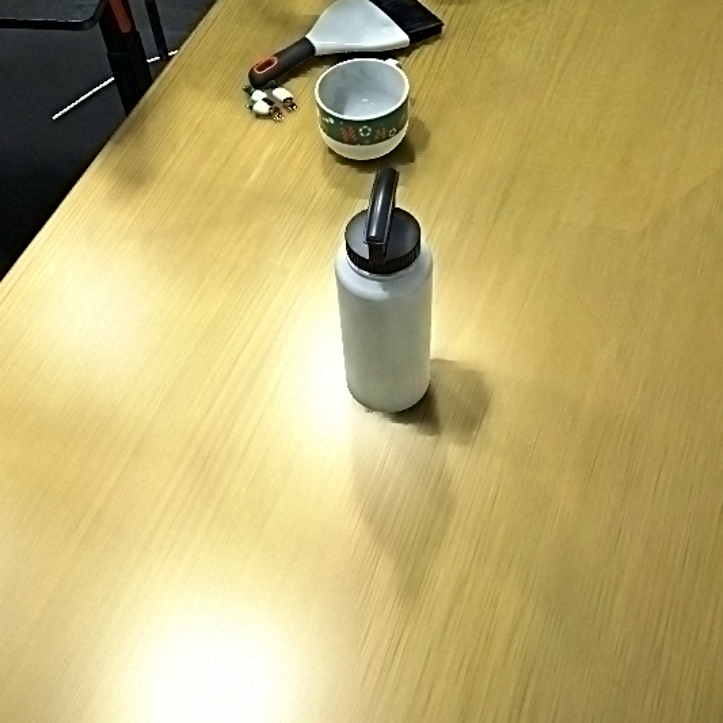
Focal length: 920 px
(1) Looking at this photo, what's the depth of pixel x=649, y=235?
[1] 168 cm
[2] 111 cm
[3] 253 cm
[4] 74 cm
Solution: [2]
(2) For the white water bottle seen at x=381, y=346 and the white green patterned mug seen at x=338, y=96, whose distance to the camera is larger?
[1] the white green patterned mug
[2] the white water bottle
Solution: [1]
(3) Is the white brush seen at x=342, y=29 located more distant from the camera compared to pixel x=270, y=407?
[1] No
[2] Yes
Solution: [2]
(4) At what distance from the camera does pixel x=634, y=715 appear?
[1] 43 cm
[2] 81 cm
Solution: [2]
